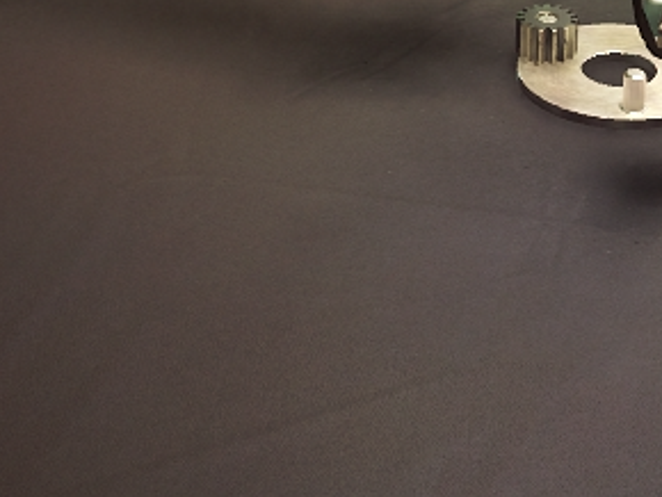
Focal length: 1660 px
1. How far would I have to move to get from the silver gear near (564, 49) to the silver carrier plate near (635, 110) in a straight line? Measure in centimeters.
7.9cm
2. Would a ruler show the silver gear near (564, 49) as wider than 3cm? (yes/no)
yes
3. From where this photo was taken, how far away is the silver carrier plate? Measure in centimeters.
Close to 106.6cm.
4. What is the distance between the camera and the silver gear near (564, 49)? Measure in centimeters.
It's roughly 111.6cm from the lens.
